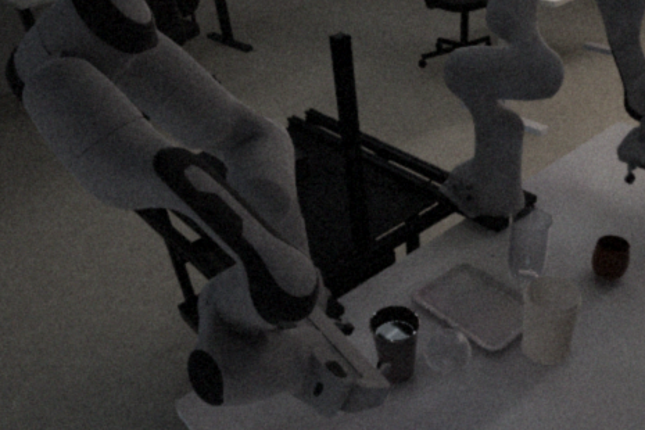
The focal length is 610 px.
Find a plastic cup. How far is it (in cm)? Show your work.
Position in the image: (544, 329)
Edges: (550, 364), (552, 276)
Size in pixels = sqrt((552 - 550)^2 + (364 - 276)^2) = 88 px
Physical size: about 16.3 cm
Depth = focal length * physical size / size in pixels = 610 * 16.3 / 88 = 113.0 cm
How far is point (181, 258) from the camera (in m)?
1.526
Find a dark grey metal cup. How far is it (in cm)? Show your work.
Position in the image: (397, 328)
Edges: (394, 305), (394, 382)
Size in pixels = 382 - 305 = 77 px
Physical size: about 14.1 cm
Depth = focal length * physical size / size in pixels = 610 * 14.1 / 77 = 111.7 cm
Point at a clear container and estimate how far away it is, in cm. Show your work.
Position in the image: (533, 247)
Edges: (507, 246), (549, 248)
Size in pixels = sqrt((549 - 507)^2 + (248 - 246)^2) = 42 px
Physical size: about 8.2 cm
Depth = focal length * physical size / size in pixels = 610 * 8.2 / 42 = 119.1 cm
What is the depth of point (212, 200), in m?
0.713
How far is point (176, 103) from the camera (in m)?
0.886
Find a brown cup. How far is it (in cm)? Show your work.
Position in the image: (606, 269)
Edges: (610, 236), (610, 281)
Size in pixels = 281 - 236 = 45 px
Physical size: about 9.7 cm
Depth = focal length * physical size / size in pixels = 610 * 9.7 / 45 = 131.5 cm
